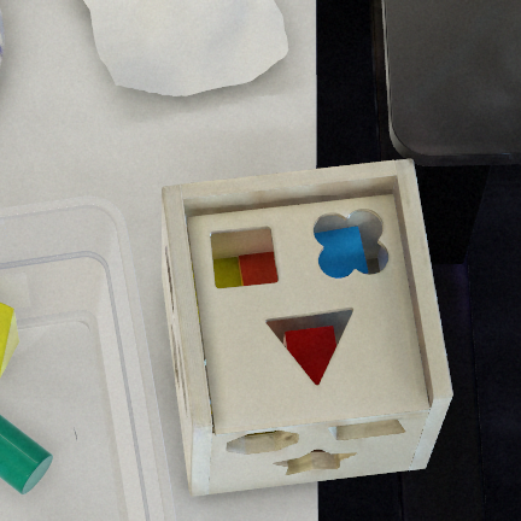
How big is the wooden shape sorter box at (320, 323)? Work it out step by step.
Physical size ~ 15.2 cm
Edge pixels: (170, 342), (438, 309)
Size in pixels = sqrt((438 - 170)**2 + (342 - 309)**2) = 270 px
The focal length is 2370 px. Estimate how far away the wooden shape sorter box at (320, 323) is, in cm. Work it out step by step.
Depth = focal length * physical size / size in pixels = 2370 * 15.2 / 270 = 133.4 cm
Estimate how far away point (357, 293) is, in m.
1.301
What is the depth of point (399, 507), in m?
2.091
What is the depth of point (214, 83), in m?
1.475
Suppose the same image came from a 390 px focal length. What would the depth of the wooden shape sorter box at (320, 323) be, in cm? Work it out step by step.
Depth = focal length * physical size / size in pixels = 390 * 15.2 / 270 = 22.0 cm
